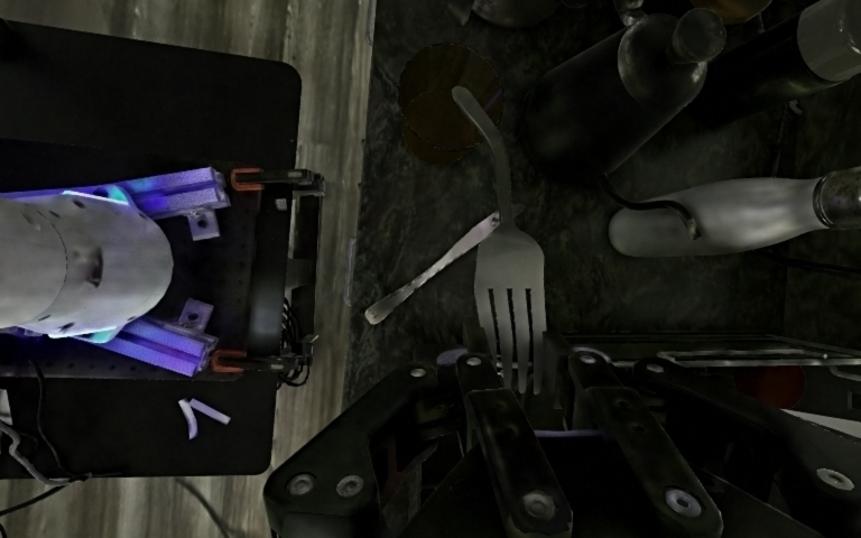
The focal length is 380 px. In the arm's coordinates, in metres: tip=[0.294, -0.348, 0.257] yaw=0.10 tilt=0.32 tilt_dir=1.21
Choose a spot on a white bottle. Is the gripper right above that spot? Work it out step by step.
White bottle: at (730, 213)
Where the gripper would land: (424, 293)
Offset right in the image ~ 0.243 m
Offset up in the image ~ 0.073 m
Image right, in the arm's axes = (cos(yaw), sin(yaw)) = (cos(0.10), sin(0.10)) = (0.995, 0.100)
Image up, in the arm's axes = (-sin(yaw), cos(yaw)) = (-0.100, 0.995)
Move = offset right * image right + offset up * image up = 0.243 * (0.995, 0.100) + 0.073 * (-0.100, 0.995) = (0.234, 0.097) m
New position = tip + move = (0.294, -0.348) + (0.234, 0.097) = (0.528, -0.251) m
Length of the move = sqrt(0.234**2 + 0.097**2) = 0.253 m
Lined up (within 0.02 m)? 0.253 >= 0.02, so no
